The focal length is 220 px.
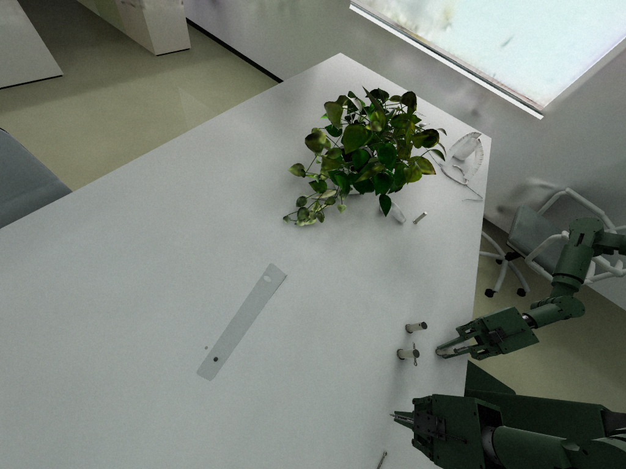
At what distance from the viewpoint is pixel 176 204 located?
2.112 ft

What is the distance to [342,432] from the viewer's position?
0.478 metres

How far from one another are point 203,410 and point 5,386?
0.341 metres

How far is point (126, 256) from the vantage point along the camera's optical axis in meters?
0.541

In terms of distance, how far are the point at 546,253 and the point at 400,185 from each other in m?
1.523

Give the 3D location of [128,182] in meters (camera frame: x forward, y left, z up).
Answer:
(0.639, 0.542, 0.151)

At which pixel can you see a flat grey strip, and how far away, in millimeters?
(211, 363), 478 millimeters

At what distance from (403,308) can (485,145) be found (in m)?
1.342

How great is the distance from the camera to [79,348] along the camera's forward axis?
0.437 meters

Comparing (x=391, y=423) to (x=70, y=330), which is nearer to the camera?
(x=70, y=330)

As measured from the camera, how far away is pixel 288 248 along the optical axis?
26.26 inches

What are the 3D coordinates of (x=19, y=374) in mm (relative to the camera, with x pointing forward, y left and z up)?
(400, 537, -256)

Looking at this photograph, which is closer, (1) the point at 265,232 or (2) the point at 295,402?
(2) the point at 295,402

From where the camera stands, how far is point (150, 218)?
0.603 m

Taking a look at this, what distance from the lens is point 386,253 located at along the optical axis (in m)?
0.754

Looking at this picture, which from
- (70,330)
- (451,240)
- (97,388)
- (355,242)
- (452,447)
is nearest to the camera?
(452,447)

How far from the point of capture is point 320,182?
68.7cm

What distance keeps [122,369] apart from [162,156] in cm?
60.8

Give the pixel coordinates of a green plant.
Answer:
(356,167)
